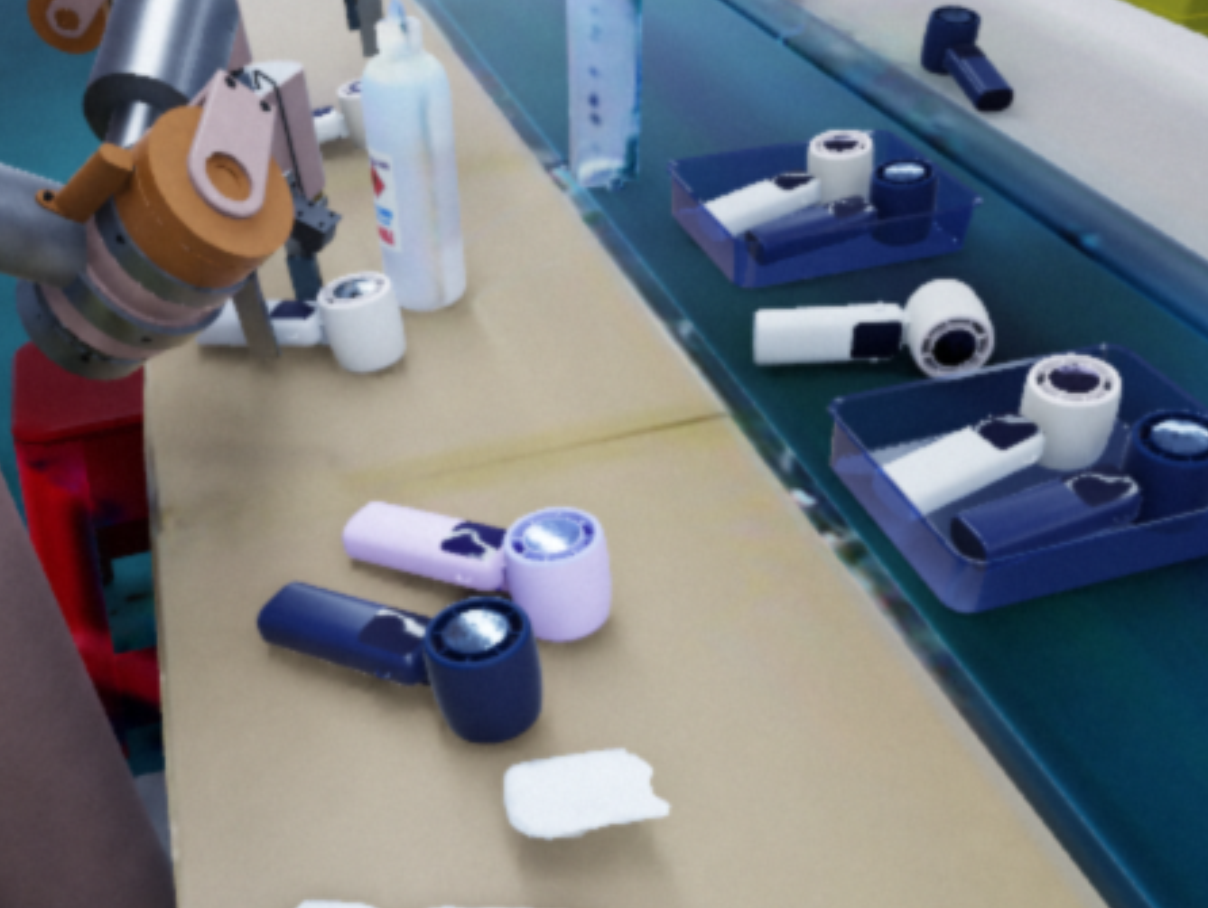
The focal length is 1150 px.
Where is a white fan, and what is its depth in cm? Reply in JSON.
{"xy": [933, 334], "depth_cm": 79.9}
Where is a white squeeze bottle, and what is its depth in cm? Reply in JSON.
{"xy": [410, 134], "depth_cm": 80.8}
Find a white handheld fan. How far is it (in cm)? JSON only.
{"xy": [339, 304], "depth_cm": 80.0}
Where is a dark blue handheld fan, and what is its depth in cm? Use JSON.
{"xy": [304, 619], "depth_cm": 60.6}
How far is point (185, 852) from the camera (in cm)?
53.4
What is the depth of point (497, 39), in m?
1.414
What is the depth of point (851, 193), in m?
0.998
